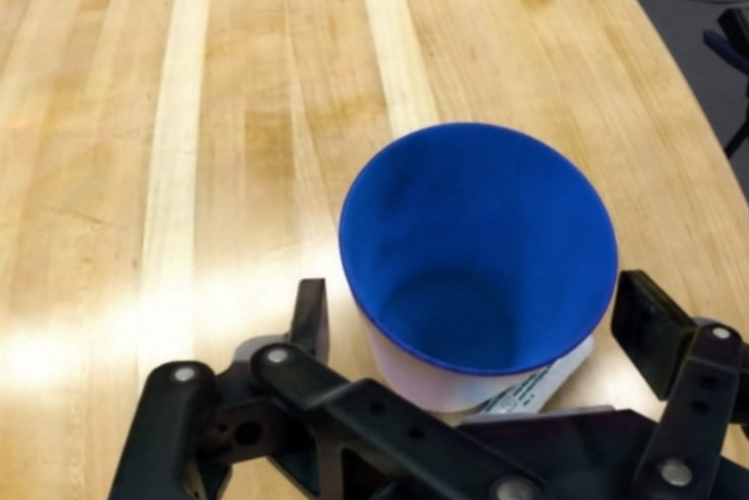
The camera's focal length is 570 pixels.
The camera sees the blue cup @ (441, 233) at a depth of 8.8 in.
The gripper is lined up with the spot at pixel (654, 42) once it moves 6.8 in right and 3.2 in up.
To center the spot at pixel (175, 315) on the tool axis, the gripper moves 4.6 in left and 1.9 in down.
